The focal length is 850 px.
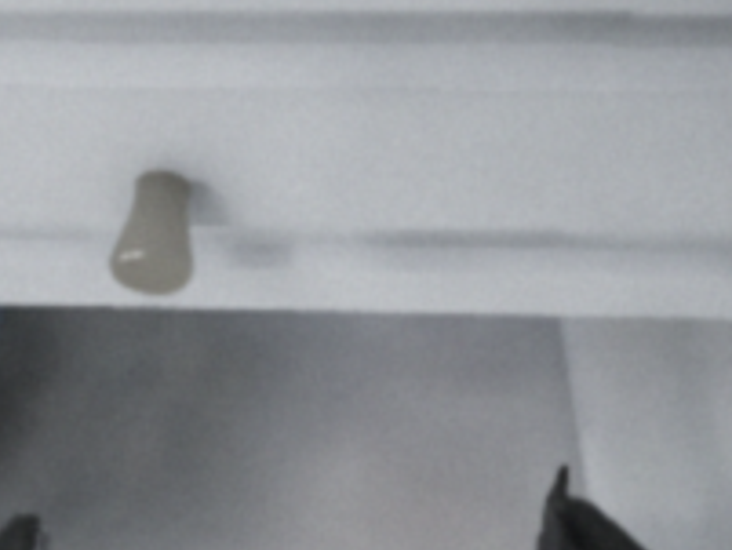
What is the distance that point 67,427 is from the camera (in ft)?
2.722

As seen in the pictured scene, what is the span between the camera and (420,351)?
89.9cm

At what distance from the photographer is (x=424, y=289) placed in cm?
22.7

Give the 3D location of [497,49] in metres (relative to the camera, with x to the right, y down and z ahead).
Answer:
(0.024, -0.043, 0.162)

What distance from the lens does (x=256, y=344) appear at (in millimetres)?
891

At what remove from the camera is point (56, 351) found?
0.871 m

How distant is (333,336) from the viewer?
901mm

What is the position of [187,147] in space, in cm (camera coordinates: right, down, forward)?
(-3.8, -2.7, 17.6)

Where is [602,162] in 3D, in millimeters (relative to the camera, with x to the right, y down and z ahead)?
(49, -24, 184)

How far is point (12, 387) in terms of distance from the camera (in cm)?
84.7

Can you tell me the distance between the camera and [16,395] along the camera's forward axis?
84.3cm

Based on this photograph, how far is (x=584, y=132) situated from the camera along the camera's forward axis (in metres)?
0.176

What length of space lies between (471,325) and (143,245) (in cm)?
77.0

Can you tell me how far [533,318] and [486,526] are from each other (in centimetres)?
22.8
